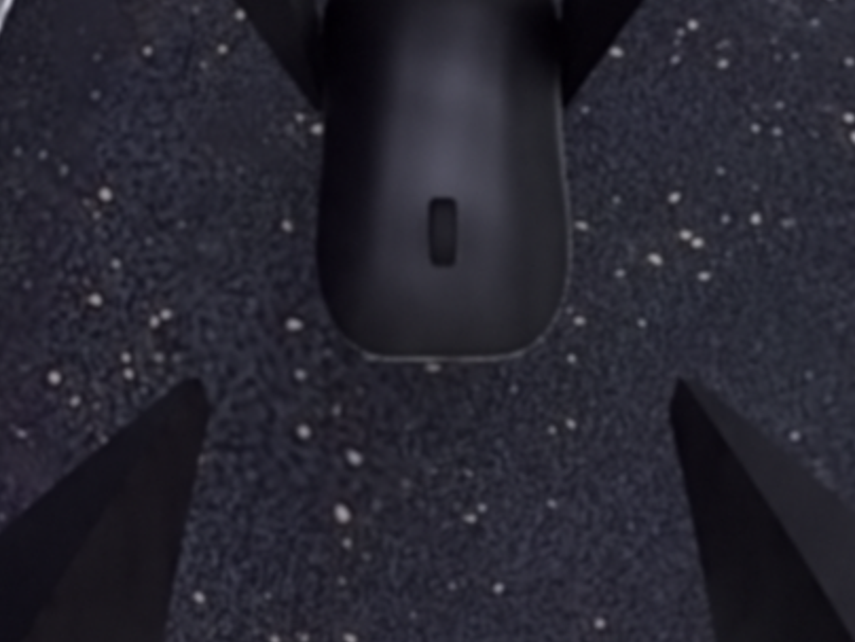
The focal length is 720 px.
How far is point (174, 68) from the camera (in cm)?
34.9
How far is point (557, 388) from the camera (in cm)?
32.5
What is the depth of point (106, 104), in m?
0.347
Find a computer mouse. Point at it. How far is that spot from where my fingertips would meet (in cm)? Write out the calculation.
Where the fingertips would meet: pixel (439, 396), depth ≈ 13.1 cm
Computer mouse: pixel (485, 240), depth ≈ 16.9 cm
Forward = object depth - fingertip depth = 16.9 - 13.1 = 3.8 cm
Right of the fingertips ≈ 1.1 cm
Down from the fingertips ≈ -3.1 cm
Total distance = √(forward² + right² + down²) = √(3.8² + 1.1² + (-3.1)²) = 5.0 cm
